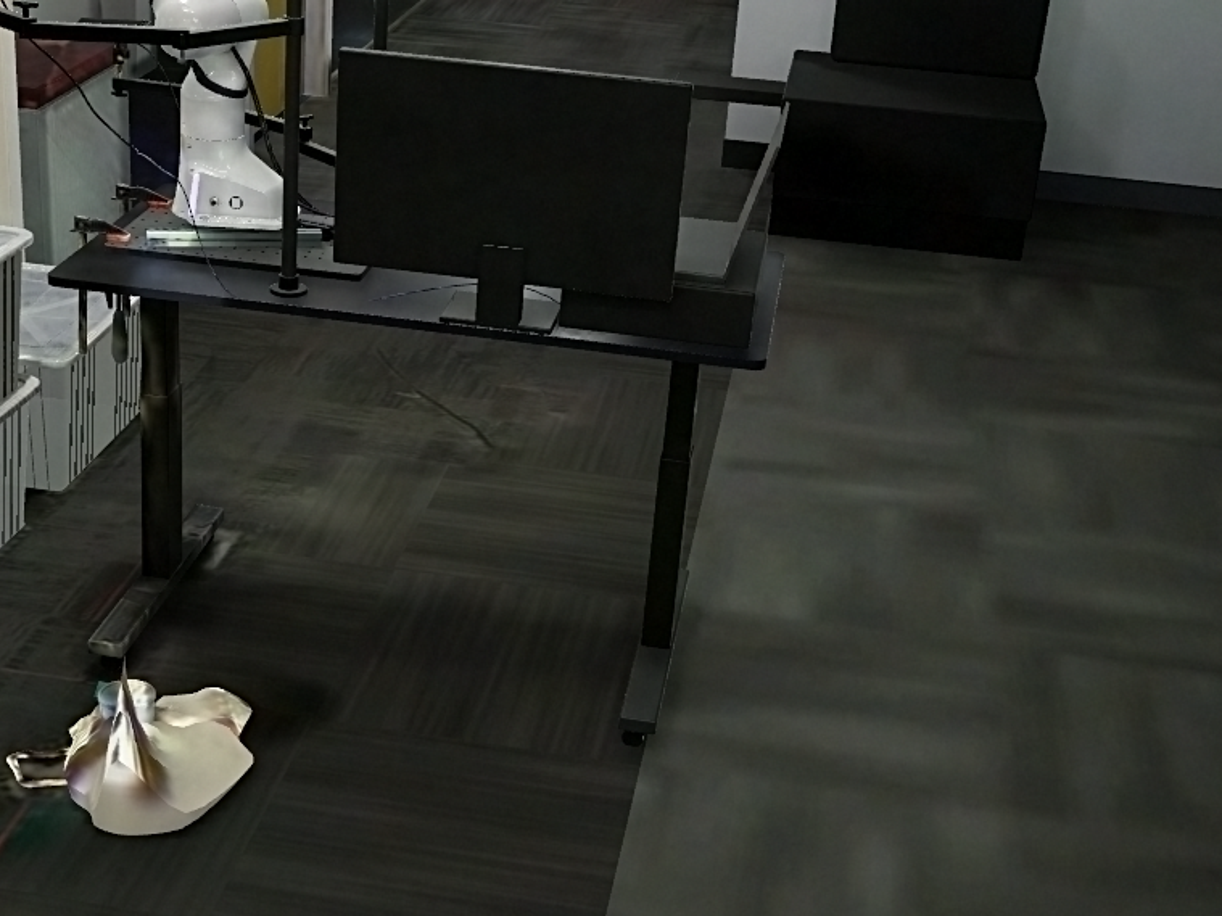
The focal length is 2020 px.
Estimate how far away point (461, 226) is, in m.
3.20
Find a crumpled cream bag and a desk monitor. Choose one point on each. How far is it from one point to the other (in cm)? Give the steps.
Crumpled cream bag: pixel (158, 789), depth ≈ 317.7 cm
Desk monitor: pixel (443, 198), depth ≈ 318.7 cm
Difference in the image plane ≈ 103.3 cm
Depth difference = 318.7 - 317.7 = 1.0 cm
Straight-line distance = sqrt(difference in the image plane^2 + depth difference^2) = sqrt(103.3^2 + 1.0^2) = 103.3 cm
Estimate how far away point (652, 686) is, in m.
3.59
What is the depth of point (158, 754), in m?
3.28
